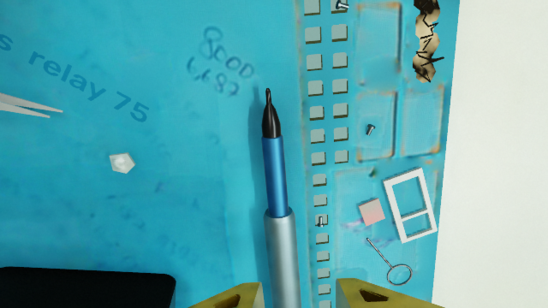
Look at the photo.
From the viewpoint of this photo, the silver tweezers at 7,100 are eleven centimetres away.
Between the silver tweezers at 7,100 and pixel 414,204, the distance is fifteen centimetres.
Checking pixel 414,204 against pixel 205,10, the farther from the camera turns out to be pixel 414,204.
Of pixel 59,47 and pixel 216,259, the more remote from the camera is pixel 216,259.
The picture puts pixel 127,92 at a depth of eleven centimetres.
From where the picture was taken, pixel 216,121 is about twelve centimetres away.
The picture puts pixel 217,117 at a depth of twelve centimetres.
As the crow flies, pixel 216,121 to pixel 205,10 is four centimetres.
